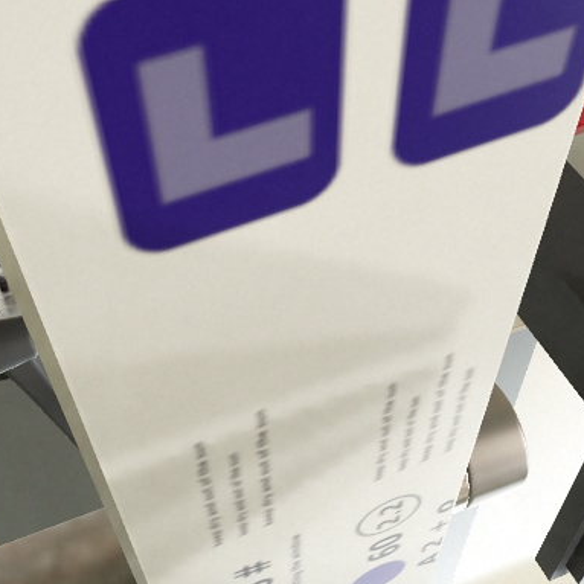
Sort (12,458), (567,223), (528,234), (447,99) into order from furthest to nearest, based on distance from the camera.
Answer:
(12,458)
(567,223)
(528,234)
(447,99)

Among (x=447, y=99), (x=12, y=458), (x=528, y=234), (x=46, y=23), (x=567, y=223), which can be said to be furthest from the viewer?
(x=12, y=458)

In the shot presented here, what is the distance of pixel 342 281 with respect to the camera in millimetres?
95

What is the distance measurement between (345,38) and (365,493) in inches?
3.44

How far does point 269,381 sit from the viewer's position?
0.341 feet

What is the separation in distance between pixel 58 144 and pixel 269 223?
0.074 ft

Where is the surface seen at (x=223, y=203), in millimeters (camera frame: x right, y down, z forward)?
(-6, -8, 78)

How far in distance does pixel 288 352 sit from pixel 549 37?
0.042 m

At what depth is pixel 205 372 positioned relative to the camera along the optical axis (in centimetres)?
9.7

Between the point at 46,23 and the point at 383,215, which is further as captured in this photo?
the point at 383,215

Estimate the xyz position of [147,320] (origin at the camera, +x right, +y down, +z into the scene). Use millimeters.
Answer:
(-14, 3, 86)

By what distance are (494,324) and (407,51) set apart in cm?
5.1

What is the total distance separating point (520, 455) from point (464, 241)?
0.146m

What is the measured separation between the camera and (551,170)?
3.75 inches

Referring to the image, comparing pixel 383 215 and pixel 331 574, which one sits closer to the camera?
pixel 383 215

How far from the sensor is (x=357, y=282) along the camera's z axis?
96mm

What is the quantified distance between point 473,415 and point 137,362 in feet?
0.205

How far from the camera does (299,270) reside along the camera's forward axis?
3.55 inches

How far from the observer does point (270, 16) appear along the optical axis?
6.6 cm

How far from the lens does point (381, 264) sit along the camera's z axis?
0.095 m

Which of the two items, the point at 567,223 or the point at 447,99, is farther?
the point at 567,223

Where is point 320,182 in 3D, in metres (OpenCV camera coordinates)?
(0.003, -0.010, 0.082)

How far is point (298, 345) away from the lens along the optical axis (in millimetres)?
101
